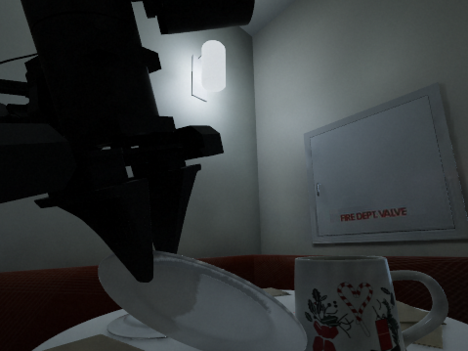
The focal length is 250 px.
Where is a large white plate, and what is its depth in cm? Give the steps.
Position in the image: (230, 312)
Edges: (99, 265), (305, 347)
Size in pixels = sqrt((305 - 99)**2 + (347 - 265)**2) = 222 px
Real size ~ 17.7 cm
Distance from the camera = focal length * real size / size in pixels = 250 * 17.7 / 222 = 19.9 cm
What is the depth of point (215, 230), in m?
1.562
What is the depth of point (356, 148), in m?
1.408
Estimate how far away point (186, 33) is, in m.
1.666
